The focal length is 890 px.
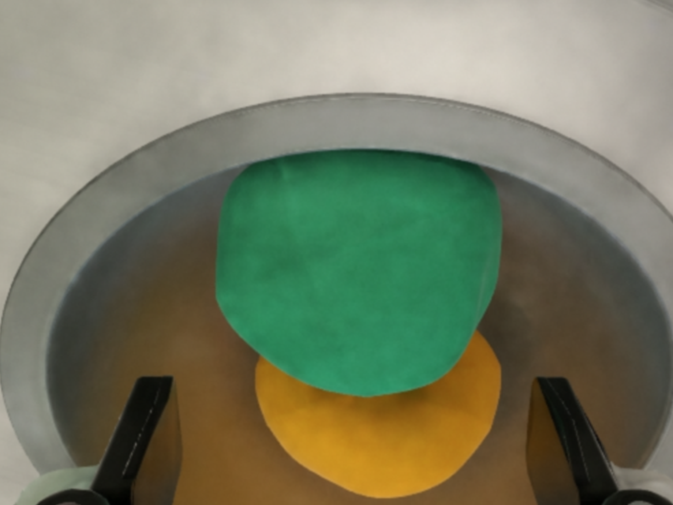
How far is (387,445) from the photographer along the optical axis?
8.41 inches

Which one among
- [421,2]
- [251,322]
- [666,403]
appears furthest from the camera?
[666,403]

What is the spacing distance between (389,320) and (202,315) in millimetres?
94

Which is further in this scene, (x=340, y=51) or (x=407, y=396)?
(x=407, y=396)

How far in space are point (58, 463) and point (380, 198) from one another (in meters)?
0.112

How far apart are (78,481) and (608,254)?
5.06 inches

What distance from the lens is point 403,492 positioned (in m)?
0.227

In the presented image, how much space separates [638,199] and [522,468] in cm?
10.9

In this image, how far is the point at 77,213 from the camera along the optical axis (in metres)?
0.176

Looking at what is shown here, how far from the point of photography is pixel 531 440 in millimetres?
171

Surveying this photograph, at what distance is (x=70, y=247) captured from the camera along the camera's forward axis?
0.180 meters

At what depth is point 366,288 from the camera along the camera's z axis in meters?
0.167

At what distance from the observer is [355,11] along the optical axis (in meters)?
0.151

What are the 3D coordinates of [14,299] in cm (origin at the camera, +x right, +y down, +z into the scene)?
(-6.8, 1.0, 18.9)

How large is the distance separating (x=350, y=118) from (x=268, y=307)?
0.040m

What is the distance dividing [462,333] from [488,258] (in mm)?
16

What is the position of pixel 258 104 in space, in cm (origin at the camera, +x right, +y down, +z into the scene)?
(-1.4, -2.7, 16.2)

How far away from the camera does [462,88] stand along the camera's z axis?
6.27 inches

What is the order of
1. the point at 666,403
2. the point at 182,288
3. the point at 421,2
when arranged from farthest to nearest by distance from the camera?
the point at 182,288 > the point at 666,403 > the point at 421,2

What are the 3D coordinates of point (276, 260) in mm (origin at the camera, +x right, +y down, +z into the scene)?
(-11, 1, 169)

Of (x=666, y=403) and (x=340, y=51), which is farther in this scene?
(x=666, y=403)

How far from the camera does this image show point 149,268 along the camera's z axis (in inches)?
9.05
